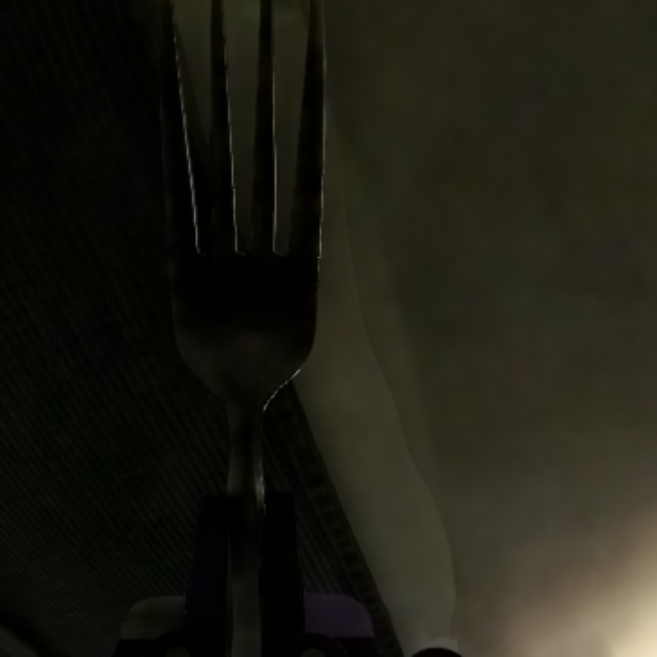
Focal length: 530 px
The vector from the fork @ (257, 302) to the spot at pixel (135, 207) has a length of four centimetres.
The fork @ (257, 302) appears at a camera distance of nine centimetres.
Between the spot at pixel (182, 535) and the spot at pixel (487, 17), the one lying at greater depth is the spot at pixel (182, 535).
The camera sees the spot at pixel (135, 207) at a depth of eleven centimetres.
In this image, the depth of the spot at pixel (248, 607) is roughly eleven centimetres.
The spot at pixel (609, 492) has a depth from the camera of seventeen centimetres.
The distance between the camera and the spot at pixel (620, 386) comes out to fifteen centimetres.
